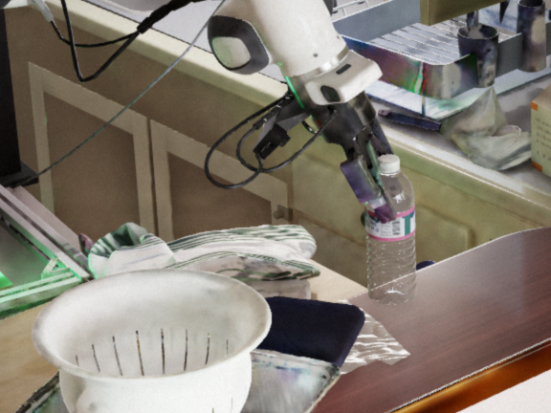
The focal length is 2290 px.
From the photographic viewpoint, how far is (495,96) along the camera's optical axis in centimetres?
381.7

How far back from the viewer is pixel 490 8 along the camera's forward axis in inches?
164.56

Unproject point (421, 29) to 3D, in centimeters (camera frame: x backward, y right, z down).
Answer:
(-418.7, 26.7, -32.5)

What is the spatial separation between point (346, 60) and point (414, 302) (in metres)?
0.34

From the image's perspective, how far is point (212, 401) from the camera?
8.254ft

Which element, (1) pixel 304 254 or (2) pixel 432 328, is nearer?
(2) pixel 432 328

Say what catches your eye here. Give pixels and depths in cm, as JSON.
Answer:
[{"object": "dish rack", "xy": [463, 75], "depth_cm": 388.7}, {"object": "dark slim utensil", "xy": [389, 116], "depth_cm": 391.9}, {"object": "plastic bottle", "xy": [401, 272], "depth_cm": 290.6}, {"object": "large white colander", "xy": [160, 402], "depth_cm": 249.2}]

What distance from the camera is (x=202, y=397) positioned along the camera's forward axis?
2.51 metres

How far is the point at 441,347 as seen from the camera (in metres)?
2.83

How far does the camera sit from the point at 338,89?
2.76 m

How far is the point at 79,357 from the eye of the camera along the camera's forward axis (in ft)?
8.71

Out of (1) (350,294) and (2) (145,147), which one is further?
(2) (145,147)

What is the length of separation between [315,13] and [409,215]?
0.29 m

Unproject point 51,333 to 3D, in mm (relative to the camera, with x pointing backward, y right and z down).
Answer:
(-2578, -253, 143)

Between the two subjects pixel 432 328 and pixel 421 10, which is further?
pixel 421 10

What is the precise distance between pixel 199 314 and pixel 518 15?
1.47 m

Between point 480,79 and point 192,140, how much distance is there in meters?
0.69

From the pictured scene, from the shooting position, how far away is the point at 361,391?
2736mm
